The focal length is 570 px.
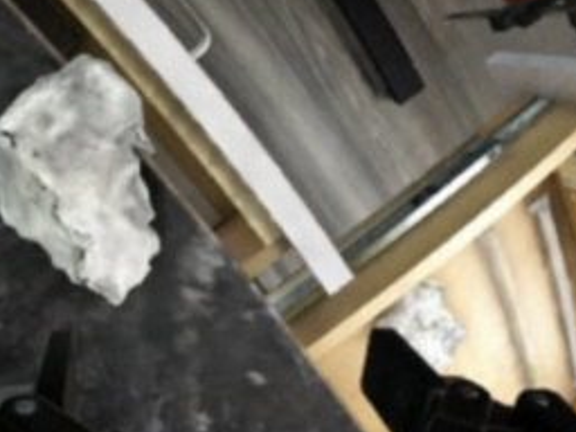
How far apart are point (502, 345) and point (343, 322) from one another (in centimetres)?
23.8

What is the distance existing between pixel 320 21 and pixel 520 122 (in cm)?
74.8

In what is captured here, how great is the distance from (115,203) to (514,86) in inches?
15.77

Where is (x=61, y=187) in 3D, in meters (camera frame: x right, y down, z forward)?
(-0.077, -0.011, 0.184)

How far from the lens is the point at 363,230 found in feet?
1.420

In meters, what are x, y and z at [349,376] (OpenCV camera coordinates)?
(0.057, 0.138, 0.484)

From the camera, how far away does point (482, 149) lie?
1.387 ft

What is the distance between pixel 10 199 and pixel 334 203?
104.2 cm

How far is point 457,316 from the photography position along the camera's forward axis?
19.59 inches

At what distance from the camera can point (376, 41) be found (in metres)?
1.059

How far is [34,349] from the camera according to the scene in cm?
24.8

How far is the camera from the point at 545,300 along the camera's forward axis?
523 mm

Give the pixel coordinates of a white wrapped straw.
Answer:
(525, 352)

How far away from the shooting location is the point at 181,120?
30.9 cm

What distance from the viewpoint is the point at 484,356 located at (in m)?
0.521

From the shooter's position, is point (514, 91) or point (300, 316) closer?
point (300, 316)
